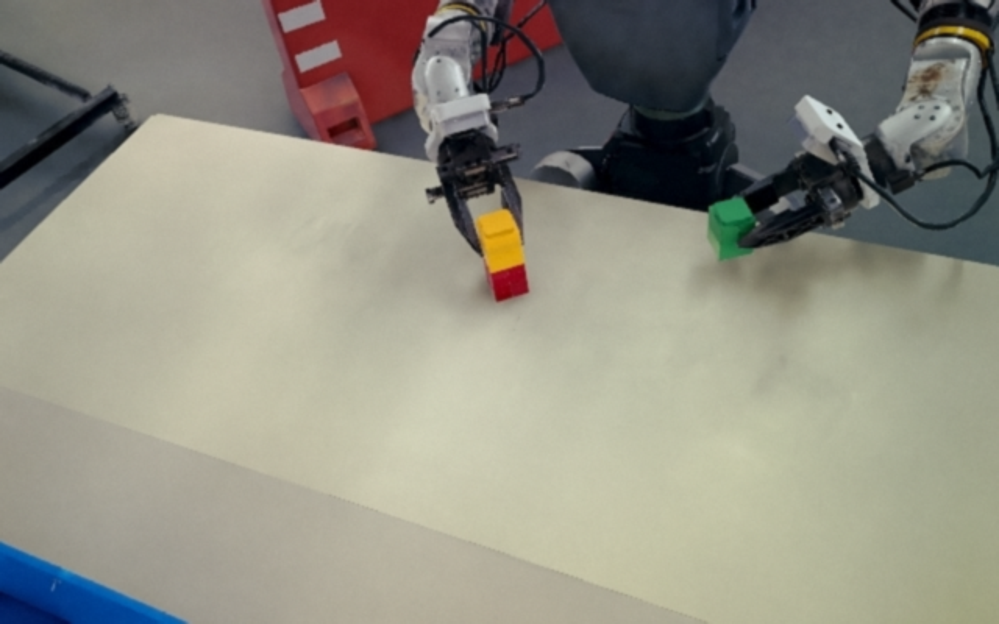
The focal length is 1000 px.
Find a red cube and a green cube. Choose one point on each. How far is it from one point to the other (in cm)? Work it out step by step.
Red cube: at (508, 286), depth ≈ 90.7 cm
Green cube: at (731, 217), depth ≈ 85.8 cm
Offset in the image plane ≈ 20.0 cm
Depth offset = 90.7 − 85.8 = 4.9 cm
Total distance = √(offset in the image plane² + depth offset²) = √(20.0² + 4.9²) = 20.6 cm
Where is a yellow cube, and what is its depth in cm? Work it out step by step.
Pixel: (503, 228)
Edge pixels: (492, 212), (508, 268)
Size in the image = √((508 − 492)² + (268 − 212)²) = 58 px
True size ≈ 5.2 cm
Depth = focal length × true size ÷ size in the image = 1000 × 5.2 ÷ 58 = 89.7 cm
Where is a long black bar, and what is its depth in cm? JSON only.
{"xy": [14, 161], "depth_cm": 232.4}
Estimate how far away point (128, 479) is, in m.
0.835
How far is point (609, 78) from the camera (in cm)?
105.0
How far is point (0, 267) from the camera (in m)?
1.047
